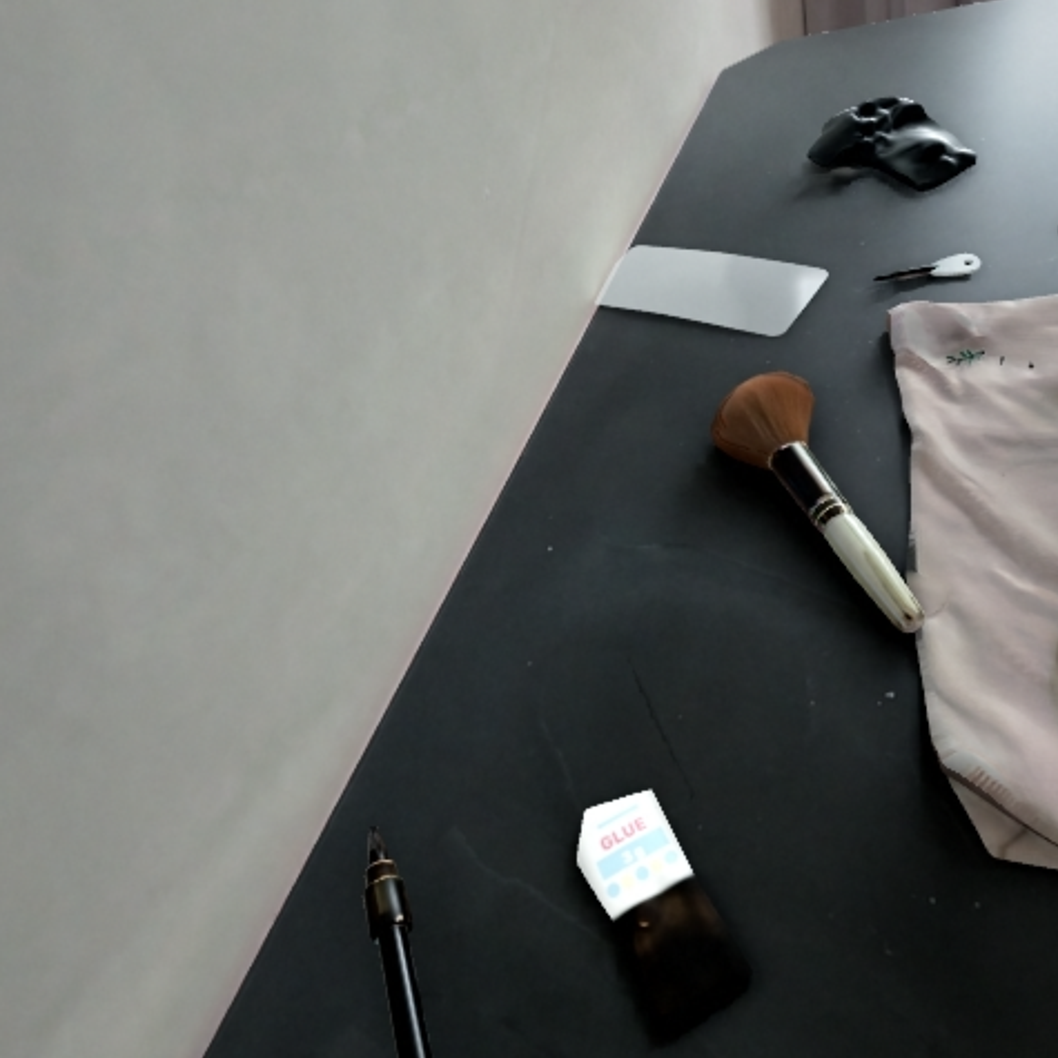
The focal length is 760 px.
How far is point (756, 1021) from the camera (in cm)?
24.4
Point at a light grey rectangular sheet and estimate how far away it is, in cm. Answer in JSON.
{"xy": [742, 304], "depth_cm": 49.5}
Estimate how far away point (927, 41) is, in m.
0.678
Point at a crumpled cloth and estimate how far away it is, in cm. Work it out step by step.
Pixel: (874, 132)
Edge pixels: (824, 122), (975, 161)
Size in the image = √((975 - 824)² + (161 - 122)²) = 156 px
True size ≈ 11.2 cm
Depth = focal length · true size / size in the image = 760 · 11.2 / 156 = 54.6 cm
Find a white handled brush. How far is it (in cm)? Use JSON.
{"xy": [771, 437], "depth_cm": 37.7}
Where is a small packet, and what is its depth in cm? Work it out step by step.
Pixel: (664, 941)
Edge pixels: (617, 926), (701, 884)
Size in the image = √((701 - 617)² + (926 - 884)²) = 94 px
True size ≈ 3.3 cm
Depth = focal length · true size / size in the image = 760 · 3.3 / 94 = 26.7 cm
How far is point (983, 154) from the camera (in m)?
0.534
